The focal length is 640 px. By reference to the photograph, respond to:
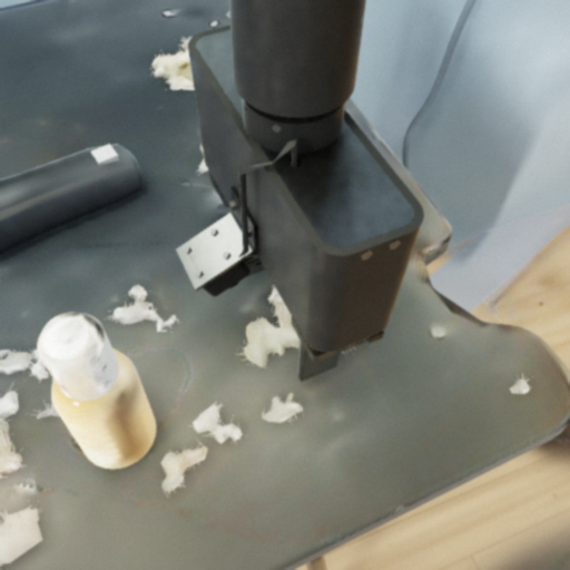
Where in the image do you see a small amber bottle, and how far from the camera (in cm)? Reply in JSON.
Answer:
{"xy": [125, 416], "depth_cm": 31.0}

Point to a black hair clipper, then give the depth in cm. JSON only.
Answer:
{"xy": [111, 176], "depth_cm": 43.9}

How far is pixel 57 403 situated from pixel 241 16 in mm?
192

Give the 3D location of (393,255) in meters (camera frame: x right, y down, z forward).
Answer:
(0.041, -0.011, 0.243)

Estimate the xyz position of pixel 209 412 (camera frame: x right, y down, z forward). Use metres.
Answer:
(-0.043, 0.073, 0.367)

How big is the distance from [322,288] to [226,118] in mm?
89

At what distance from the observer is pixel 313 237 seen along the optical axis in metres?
0.233

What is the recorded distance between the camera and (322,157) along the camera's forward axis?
257 millimetres

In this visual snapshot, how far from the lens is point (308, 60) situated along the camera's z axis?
220 mm

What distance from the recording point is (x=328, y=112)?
25.0 cm

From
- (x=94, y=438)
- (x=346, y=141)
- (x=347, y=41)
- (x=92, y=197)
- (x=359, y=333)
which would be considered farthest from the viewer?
(x=92, y=197)

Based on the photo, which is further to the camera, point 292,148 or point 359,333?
point 359,333

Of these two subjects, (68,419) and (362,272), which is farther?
(68,419)

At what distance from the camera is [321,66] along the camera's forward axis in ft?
0.732

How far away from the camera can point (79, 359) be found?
269 mm

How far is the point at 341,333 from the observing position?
0.907 feet

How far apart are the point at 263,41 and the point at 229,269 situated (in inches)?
4.79

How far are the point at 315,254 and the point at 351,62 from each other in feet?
0.230

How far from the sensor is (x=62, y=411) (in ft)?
0.986
